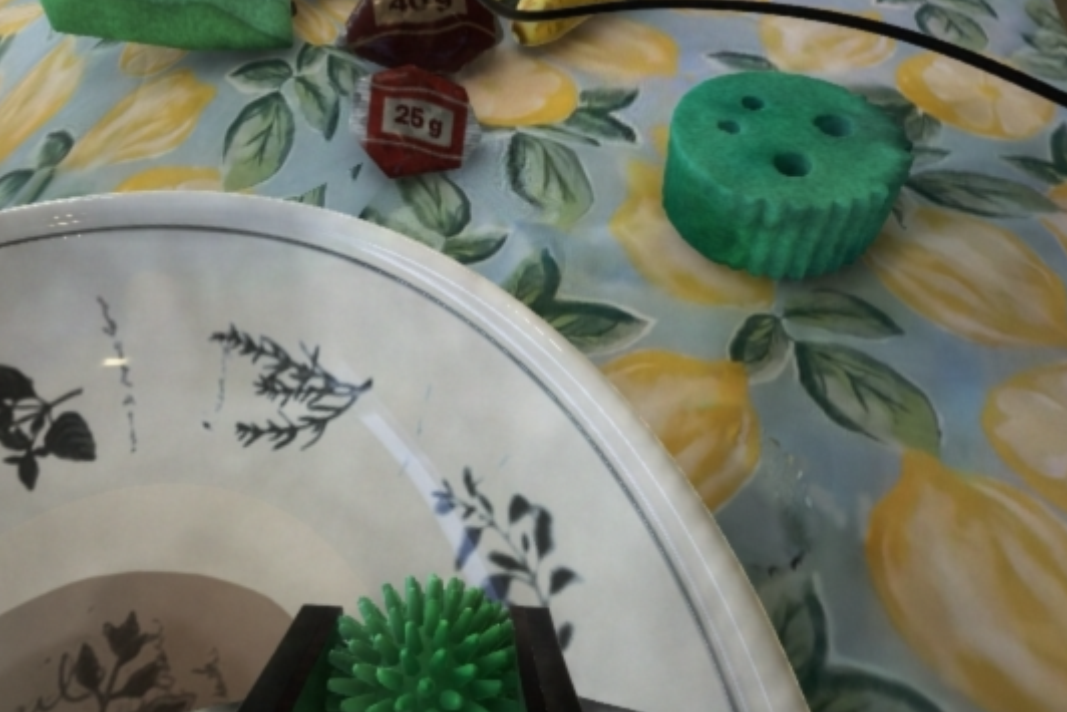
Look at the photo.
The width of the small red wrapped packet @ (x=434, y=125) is 6 cm.
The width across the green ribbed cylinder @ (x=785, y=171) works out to 9 cm.
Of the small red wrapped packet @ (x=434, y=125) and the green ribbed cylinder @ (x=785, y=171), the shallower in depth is the green ribbed cylinder.
